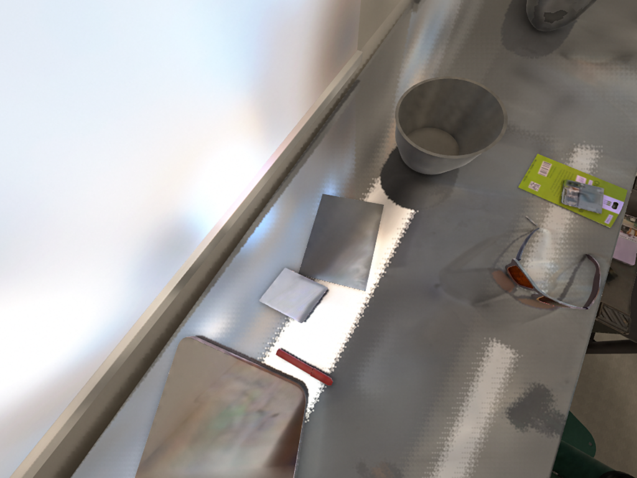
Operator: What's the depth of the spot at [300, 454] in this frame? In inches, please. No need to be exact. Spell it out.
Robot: seventeen inches
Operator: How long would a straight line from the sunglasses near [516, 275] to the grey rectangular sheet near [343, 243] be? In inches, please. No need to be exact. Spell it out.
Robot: fourteen inches
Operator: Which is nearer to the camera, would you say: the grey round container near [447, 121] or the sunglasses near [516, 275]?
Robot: the sunglasses
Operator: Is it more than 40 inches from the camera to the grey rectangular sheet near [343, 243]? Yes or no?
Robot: no
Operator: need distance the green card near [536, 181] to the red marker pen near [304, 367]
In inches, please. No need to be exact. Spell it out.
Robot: twenty-seven inches
